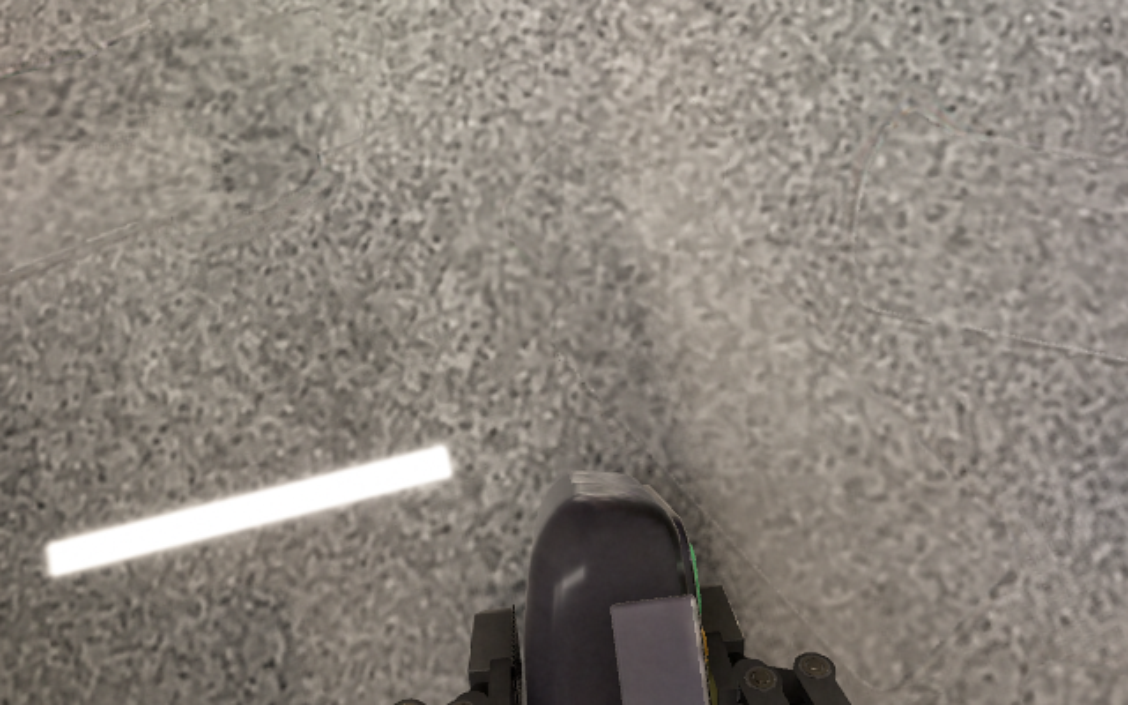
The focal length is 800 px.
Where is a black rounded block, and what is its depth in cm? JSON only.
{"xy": [626, 556], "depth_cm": 14.3}
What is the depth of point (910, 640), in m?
0.23
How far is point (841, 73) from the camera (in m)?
0.25
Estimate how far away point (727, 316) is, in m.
0.24
